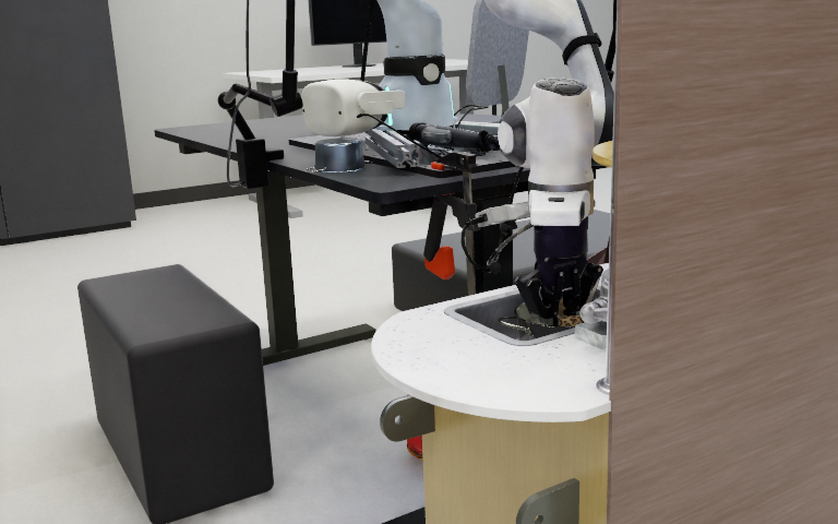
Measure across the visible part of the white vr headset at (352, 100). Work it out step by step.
True size ≈ 9.5 cm
Edges: (352, 79), (352, 134)
Size in the image = 134 - 79 = 55 px
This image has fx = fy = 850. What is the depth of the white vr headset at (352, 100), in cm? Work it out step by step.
Distance from the camera = focal length × true size / size in the image = 850 × 9.5 / 55 = 146.8 cm
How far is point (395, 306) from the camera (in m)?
2.940
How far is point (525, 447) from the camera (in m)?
1.046
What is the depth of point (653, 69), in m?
0.818
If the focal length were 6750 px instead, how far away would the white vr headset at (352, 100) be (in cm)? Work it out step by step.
Distance from the camera = focal length × true size / size in the image = 6750 × 9.5 / 55 = 1165.9 cm
